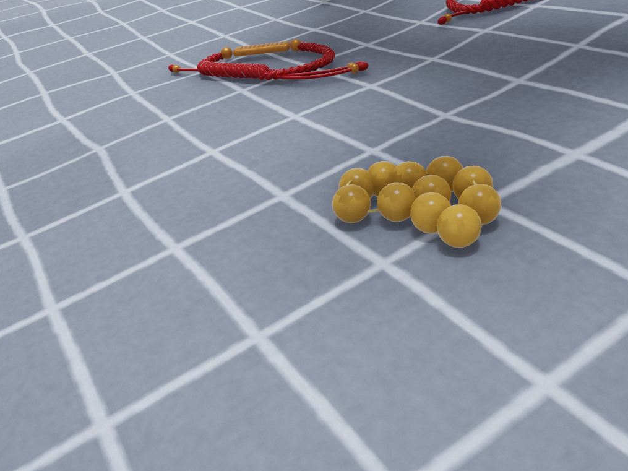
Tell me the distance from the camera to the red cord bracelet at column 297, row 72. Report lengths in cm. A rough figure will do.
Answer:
28
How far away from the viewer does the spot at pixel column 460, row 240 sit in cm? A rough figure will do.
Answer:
14
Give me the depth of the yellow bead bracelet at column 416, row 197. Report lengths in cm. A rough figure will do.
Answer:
16
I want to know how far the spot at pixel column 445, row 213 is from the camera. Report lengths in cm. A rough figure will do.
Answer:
15
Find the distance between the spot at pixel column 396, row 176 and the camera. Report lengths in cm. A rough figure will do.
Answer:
17
